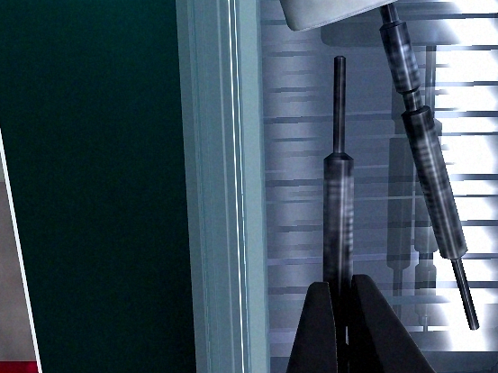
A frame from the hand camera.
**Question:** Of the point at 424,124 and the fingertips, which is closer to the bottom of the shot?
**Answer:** the fingertips

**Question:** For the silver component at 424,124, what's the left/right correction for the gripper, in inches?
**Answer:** 0.7 inches right

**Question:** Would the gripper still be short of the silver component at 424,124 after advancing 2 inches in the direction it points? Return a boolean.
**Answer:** false

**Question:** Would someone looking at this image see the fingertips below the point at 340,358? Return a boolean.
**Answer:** false

